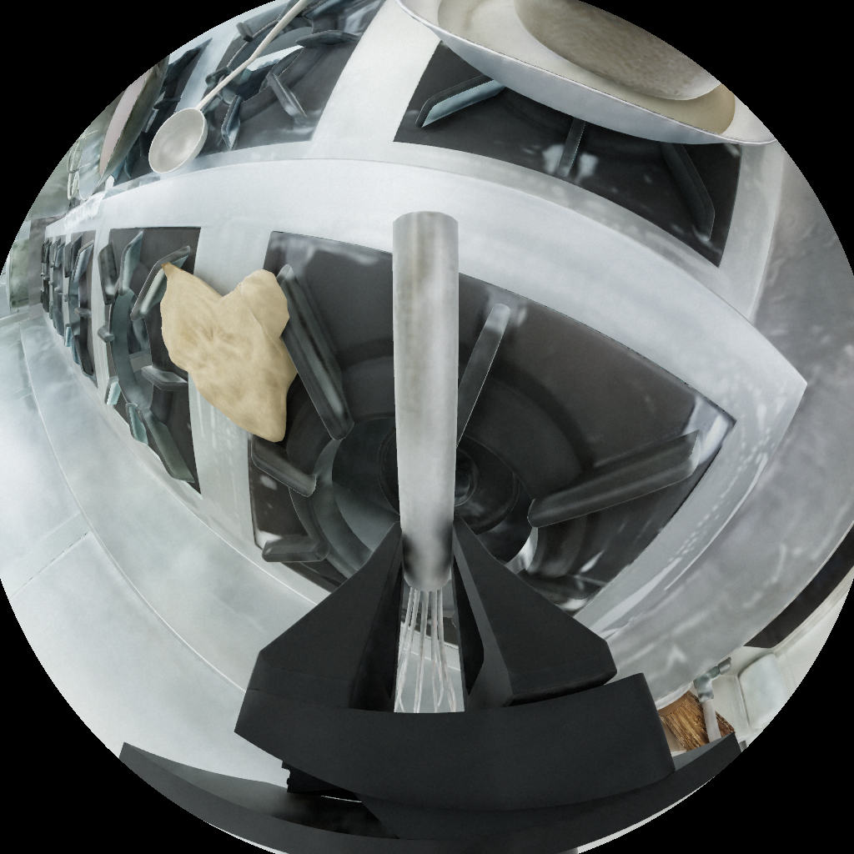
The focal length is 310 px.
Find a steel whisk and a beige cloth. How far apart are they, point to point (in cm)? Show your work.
Steel whisk: pixel (424, 336), depth ≈ 7.7 cm
Beige cloth: pixel (253, 362), depth ≈ 16.9 cm
Difference across the image ≈ 10.7 cm
Depth difference = 16.9 − 7.7 = 9.2 cm
Straight-line distance = √(difference across the image² + depth difference²) = √(10.7² + 9.2²) = 14.1 cm
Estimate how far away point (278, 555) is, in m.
0.24
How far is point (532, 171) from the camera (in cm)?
17.8
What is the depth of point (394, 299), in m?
0.08
